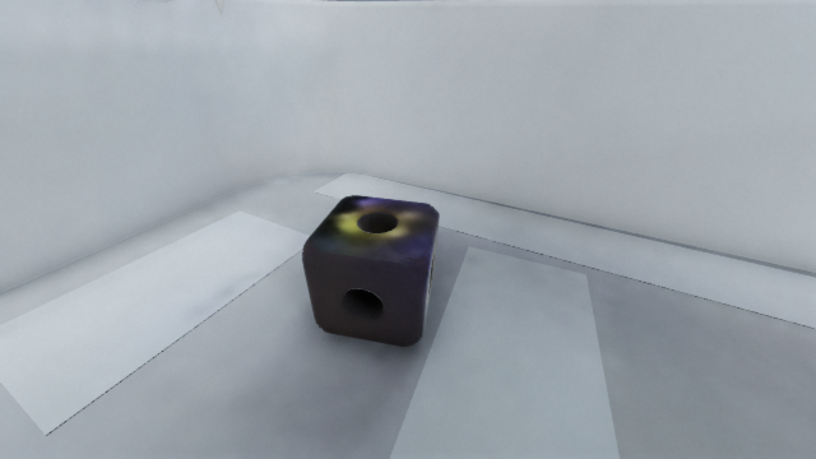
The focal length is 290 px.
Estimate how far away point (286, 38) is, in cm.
17.1
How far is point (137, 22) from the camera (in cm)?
12.7
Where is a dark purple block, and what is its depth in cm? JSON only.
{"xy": [374, 296], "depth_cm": 9.1}
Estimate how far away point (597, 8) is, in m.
0.126
